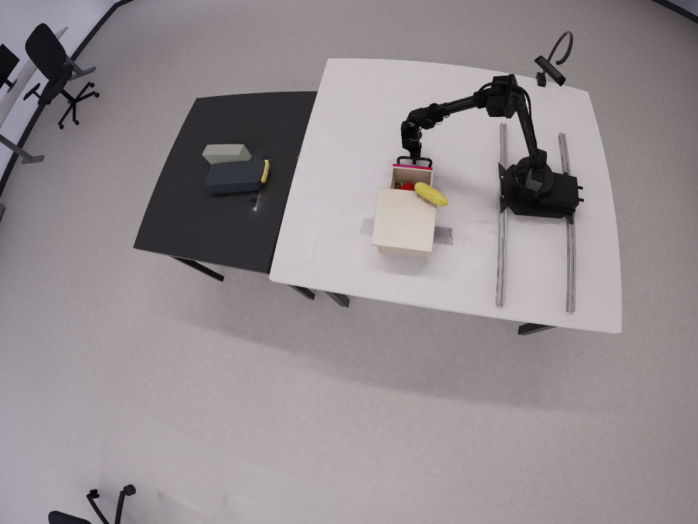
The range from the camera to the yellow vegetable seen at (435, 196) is 79.5 cm.
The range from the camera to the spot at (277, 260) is 96.3 cm.
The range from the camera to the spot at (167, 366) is 168.6 cm.
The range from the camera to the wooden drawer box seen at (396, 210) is 83.4 cm.
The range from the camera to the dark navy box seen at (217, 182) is 109.3 cm.
